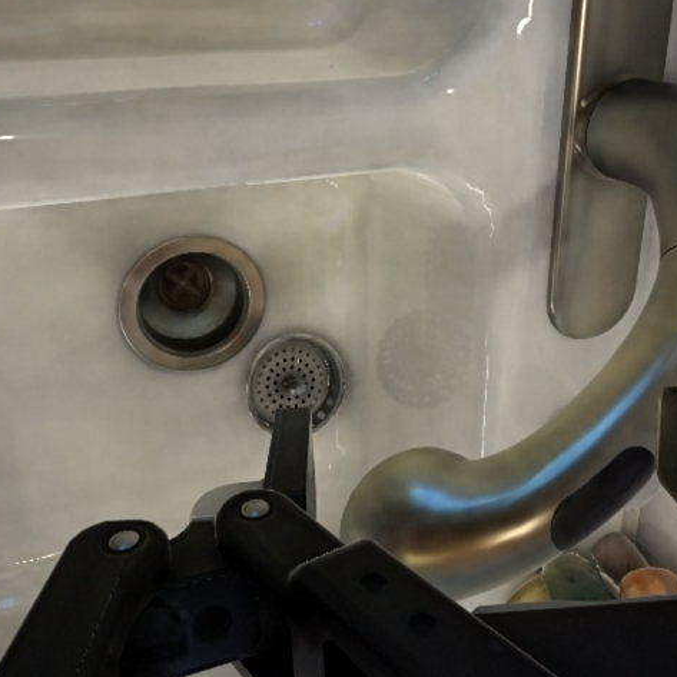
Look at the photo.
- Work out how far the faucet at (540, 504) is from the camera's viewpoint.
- 23.5 centimeters
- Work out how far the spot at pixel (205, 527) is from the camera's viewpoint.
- 12.3 centimeters
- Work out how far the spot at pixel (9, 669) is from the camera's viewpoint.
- 8.7 centimeters
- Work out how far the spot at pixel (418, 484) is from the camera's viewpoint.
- 24.7 centimeters
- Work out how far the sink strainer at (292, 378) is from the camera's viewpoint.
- 64.8 centimeters
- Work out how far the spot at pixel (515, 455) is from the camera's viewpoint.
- 24.8 centimeters
